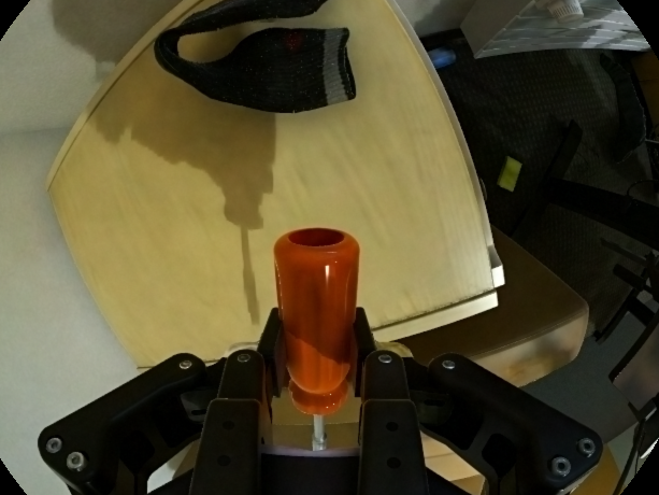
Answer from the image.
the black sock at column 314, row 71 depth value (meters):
0.142
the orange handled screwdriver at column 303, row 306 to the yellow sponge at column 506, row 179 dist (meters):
0.986
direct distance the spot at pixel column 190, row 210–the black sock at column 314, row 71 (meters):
0.169
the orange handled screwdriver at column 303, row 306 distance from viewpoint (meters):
0.087
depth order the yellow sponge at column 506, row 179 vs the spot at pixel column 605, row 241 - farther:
yellow sponge at column 506, row 179
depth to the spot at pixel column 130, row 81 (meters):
0.190
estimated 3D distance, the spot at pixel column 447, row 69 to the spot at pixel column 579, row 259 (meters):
1.000
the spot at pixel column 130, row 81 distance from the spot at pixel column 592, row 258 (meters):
1.603
